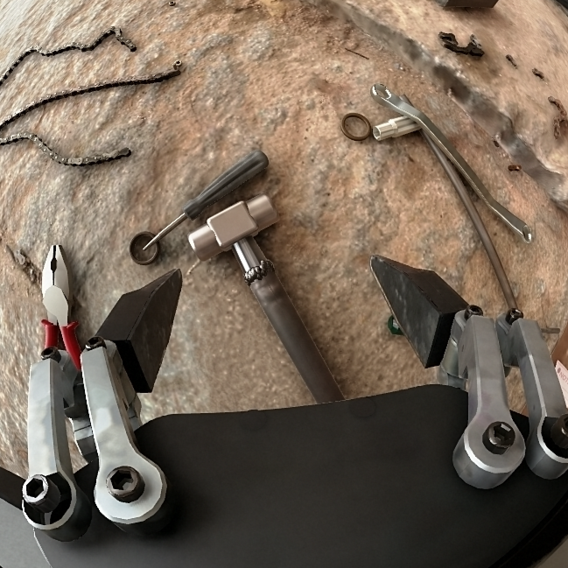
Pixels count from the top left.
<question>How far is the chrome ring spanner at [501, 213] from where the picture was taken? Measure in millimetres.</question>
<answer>It's roughly 296 millimetres from the lens.</answer>
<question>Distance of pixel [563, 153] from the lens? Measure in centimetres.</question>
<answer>About 26.6 centimetres from the camera.</answer>
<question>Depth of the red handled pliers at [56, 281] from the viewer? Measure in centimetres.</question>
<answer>Looks like 25.6 centimetres.</answer>
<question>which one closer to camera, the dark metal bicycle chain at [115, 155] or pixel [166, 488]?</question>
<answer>Pixel [166, 488] is in front.</answer>
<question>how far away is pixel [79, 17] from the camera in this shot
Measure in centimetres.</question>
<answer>Roughly 26.5 centimetres.</answer>
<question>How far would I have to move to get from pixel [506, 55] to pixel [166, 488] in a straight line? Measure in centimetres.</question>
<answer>About 49.8 centimetres apart.</answer>
